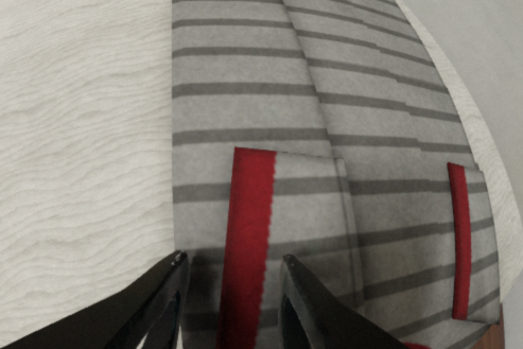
Q: Up or down from the gripper's aim in the wrist cam: how far to the spot at (69, 46)? Measure in cm. No need to be exact.
A: Up by 9 cm
Q: can u tell if the spot at (69, 46) is left or right of gripper
A: Left
Q: What's the spacing between the jaw tips and the spot at (493, 108)? Measure in cm. No need to be exact.
A: 35 cm
Q: Relative to the gripper, where exactly is the spot at (434, 302): left/right, above/below, ahead/behind? Measure in cm. No need to be exact.
A: Right by 11 cm, down by 4 cm, forward by 1 cm
Q: How far must you still advance to be level with the spot at (69, 46)? Measure in cm. No need to be exact.
A: 8 cm
